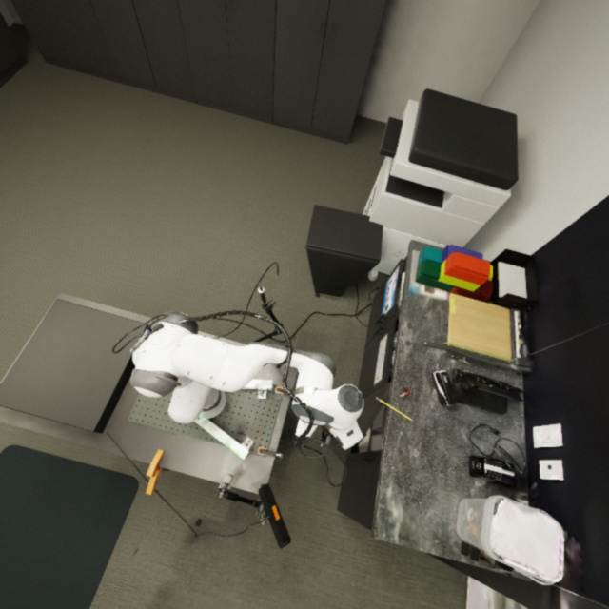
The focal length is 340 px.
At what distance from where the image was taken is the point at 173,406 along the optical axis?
1.068 meters

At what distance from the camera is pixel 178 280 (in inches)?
101.67

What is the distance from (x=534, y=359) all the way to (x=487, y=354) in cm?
21.6

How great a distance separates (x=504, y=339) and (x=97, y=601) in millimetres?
2474

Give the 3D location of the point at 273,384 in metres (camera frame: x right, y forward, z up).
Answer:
(-0.144, 1.564, -0.373)

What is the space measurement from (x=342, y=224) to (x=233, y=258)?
962 millimetres

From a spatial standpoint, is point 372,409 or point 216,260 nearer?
point 372,409

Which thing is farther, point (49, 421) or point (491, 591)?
point (491, 591)

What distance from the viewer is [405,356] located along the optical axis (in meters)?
1.602

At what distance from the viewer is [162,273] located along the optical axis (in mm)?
2590

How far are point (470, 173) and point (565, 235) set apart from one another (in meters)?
0.550

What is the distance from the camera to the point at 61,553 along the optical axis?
1.810 meters

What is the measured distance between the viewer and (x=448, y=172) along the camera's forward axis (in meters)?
1.829

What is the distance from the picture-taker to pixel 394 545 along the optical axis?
2.009 m

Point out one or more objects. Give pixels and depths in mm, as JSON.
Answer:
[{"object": "black cabinet", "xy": [385, 302], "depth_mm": 2151}, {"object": "black hole punch", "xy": [490, 398], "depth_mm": 1548}, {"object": "clear plastic tub", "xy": [521, 536], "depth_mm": 1103}, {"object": "green toy block", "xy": [429, 269], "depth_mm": 1731}]

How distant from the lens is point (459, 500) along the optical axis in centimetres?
136.3

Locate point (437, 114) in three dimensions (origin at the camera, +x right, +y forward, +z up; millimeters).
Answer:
(751, 1904, 1073)

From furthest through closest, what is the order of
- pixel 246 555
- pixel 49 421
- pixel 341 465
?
pixel 341 465 > pixel 246 555 > pixel 49 421
